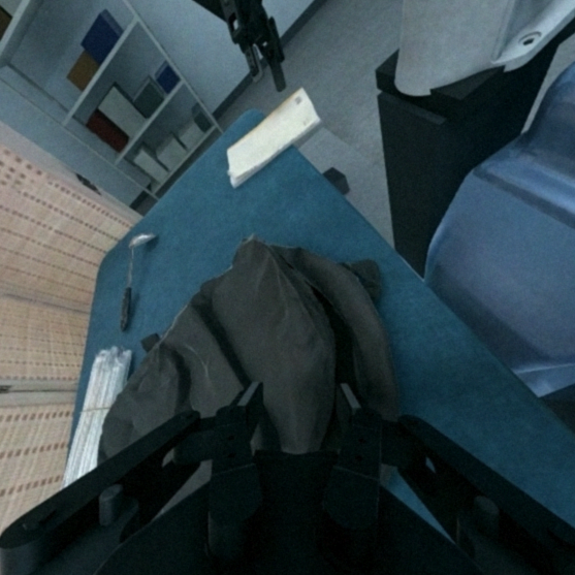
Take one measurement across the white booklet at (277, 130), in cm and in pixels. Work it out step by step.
Real size ~ 20.5 cm
Opposite edges: (229, 168), (311, 104)
Size in pixels = sqrt((311 - 229)**2 + (168 - 104)**2) = 104 px
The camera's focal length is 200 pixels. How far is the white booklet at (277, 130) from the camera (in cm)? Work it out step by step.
Distance from the camera = focal length * real size / size in pixels = 200 * 20.5 / 104 = 39.4 cm
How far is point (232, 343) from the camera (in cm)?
28.3
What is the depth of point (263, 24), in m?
0.372
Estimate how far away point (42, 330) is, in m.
0.624
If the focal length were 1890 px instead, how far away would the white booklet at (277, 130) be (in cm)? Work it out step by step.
Distance from the camera = focal length * real size / size in pixels = 1890 * 20.5 / 104 = 372.5 cm
